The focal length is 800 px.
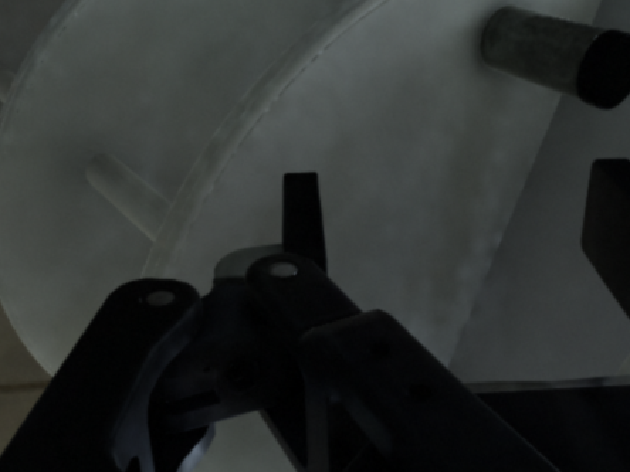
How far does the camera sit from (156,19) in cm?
66.7

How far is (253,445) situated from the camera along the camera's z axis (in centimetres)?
55.2

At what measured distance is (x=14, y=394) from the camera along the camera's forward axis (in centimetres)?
115.3

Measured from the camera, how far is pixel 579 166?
0.582 meters

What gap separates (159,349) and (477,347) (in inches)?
21.90

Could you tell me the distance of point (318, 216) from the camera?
0.145 meters

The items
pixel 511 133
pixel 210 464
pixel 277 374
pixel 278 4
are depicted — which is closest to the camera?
pixel 277 374

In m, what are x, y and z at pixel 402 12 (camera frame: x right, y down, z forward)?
(0.051, -0.131, 0.470)

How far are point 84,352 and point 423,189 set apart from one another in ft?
1.498

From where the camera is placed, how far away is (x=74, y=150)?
67.3 centimetres

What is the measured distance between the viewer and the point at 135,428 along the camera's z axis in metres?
0.099

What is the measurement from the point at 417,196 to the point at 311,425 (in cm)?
44.6

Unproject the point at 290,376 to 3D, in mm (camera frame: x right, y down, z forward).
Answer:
(-4, 22, 125)

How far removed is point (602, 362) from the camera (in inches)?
22.00

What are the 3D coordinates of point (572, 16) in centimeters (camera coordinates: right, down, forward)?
(18.2, -15.5, 56.6)

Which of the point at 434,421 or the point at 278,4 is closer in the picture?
the point at 434,421

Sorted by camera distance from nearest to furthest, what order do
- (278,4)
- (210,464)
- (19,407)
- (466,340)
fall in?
(210,464)
(466,340)
(278,4)
(19,407)

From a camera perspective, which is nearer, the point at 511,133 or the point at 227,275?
the point at 227,275

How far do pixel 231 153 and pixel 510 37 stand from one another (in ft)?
0.632

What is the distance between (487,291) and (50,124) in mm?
376

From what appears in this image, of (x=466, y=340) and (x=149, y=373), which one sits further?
(x=466, y=340)

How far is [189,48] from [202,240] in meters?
0.300

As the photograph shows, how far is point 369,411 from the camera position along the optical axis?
0.090 metres
